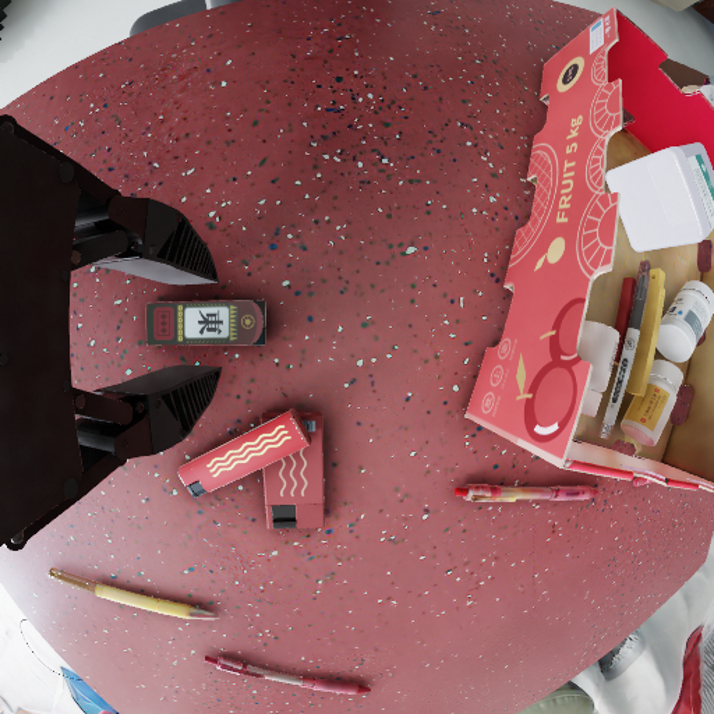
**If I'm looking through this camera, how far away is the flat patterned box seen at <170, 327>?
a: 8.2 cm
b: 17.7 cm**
b

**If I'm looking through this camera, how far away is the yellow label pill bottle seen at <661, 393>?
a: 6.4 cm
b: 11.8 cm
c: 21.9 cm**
c

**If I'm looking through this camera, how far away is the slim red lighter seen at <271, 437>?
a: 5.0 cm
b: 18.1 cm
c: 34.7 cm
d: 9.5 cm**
b

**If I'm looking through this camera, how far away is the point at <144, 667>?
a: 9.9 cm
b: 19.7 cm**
b

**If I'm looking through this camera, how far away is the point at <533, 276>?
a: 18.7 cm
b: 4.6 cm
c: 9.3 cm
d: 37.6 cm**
a

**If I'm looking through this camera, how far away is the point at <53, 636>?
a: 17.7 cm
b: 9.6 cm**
a

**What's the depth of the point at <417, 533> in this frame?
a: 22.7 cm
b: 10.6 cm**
a

